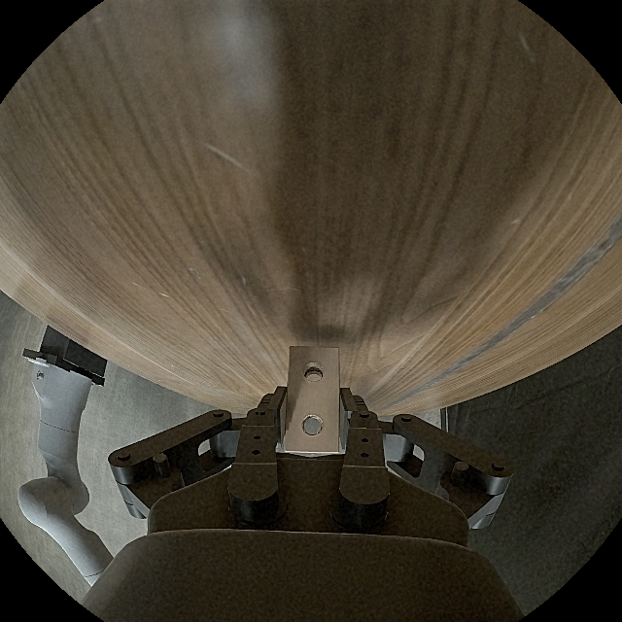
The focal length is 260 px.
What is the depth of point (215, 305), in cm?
14.0
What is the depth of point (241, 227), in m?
0.09
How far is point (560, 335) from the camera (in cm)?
18.5
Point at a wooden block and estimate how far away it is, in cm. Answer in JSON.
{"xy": [324, 392], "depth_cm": 13.8}
